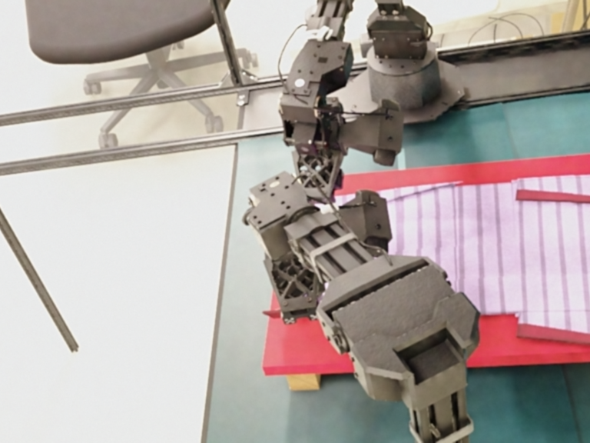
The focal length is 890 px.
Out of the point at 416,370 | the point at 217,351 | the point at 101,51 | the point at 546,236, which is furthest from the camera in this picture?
the point at 101,51

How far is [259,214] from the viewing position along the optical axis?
34.80 inches

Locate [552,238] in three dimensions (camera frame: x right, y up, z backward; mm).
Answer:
(354, -24, -1210)

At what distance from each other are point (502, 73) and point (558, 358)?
721 mm

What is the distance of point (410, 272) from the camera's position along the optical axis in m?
0.713

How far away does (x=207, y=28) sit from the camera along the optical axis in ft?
8.646

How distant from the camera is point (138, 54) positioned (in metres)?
2.606

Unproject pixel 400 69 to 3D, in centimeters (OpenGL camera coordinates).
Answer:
(18.2, 26.2, -152.6)

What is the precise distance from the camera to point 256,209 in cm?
89.6

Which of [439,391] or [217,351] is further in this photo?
[217,351]

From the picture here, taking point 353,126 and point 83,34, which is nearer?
point 353,126

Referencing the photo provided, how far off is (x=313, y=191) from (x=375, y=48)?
472mm

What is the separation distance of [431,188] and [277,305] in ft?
0.980

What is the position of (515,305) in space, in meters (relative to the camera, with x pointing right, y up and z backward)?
(0.285, -0.109, -1.139)

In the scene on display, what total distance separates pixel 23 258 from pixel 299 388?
1.116 metres

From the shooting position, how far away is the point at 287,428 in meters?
1.175

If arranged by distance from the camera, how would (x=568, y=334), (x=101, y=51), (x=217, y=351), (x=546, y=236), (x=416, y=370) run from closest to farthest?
(x=416, y=370)
(x=568, y=334)
(x=546, y=236)
(x=217, y=351)
(x=101, y=51)

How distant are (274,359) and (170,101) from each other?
788mm

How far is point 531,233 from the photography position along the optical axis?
1.225m

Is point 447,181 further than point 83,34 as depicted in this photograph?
No

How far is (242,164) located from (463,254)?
20.62 inches

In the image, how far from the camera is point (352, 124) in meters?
1.150

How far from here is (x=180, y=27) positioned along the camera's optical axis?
259.4cm
